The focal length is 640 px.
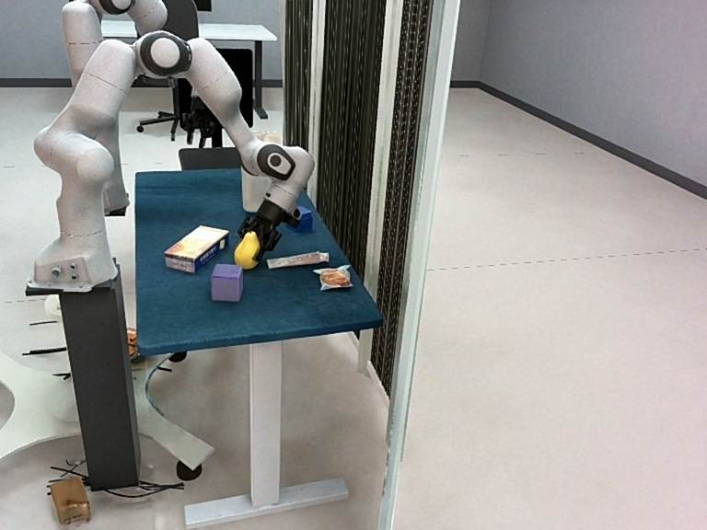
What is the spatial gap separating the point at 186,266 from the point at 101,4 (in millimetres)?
801

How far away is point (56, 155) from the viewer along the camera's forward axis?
151.8cm

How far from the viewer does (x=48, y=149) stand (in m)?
1.542

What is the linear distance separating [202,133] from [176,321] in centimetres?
99.4

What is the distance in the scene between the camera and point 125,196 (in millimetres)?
2145

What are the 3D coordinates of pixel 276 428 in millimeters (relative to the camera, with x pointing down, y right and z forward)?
(464, -218, 1820)

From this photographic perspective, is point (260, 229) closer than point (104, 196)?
Yes

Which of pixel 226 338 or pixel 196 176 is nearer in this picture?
pixel 226 338

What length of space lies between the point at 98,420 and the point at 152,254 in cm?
50.8

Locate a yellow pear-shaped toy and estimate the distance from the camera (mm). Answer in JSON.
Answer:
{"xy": [241, 252], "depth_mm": 1793}

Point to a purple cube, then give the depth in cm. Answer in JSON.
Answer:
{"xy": [232, 289], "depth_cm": 164.6}

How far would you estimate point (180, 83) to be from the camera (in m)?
3.375

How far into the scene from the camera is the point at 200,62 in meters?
1.617

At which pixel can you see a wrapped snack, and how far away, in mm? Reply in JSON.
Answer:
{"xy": [341, 281], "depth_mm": 1763}

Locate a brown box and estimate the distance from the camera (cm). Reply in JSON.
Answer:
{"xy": [67, 489], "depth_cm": 190.1}

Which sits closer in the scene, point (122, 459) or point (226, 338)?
point (226, 338)

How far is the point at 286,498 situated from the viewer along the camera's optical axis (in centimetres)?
197.9

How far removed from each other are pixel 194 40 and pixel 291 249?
2.156ft

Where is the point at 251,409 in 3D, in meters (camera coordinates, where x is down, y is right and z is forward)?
(0.405, -0.284, 1.788)

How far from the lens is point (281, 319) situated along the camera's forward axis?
1605mm

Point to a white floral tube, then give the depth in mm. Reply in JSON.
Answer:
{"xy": [283, 260], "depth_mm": 1865}

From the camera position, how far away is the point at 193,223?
2.086 meters
